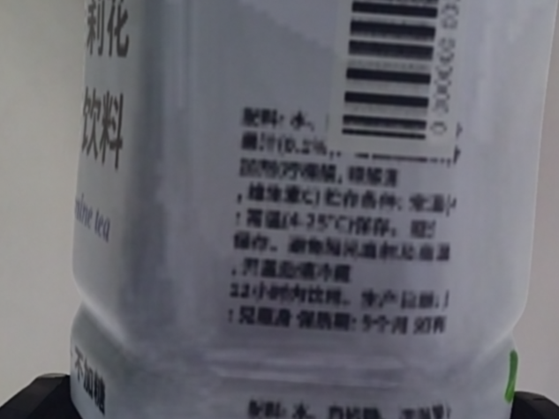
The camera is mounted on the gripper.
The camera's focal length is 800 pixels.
What's the range from the camera to point column 355, row 401 in inches? Tell me briefly. 3.5 inches.
Depth to point column 511, row 12, please. (Unit: inches) Tell me briefly. Estimated at 3.4 inches.
If I'm looking through this camera, how far away is point column 502, row 101 in inches? Tell me briefly. About 3.5 inches from the camera.
